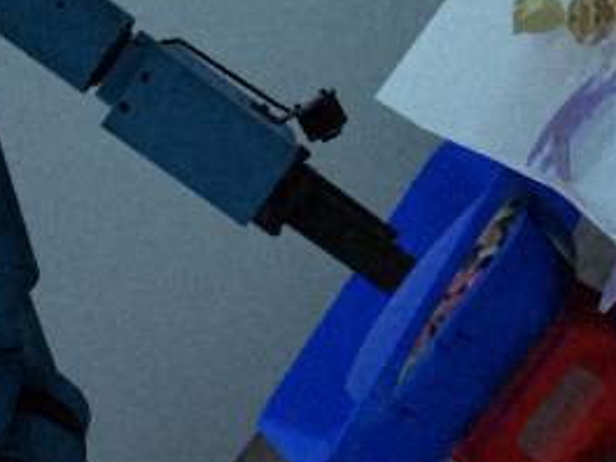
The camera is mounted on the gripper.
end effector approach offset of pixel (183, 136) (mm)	379
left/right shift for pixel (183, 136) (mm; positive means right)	-92
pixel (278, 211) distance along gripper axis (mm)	371
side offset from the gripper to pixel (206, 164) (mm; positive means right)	-81
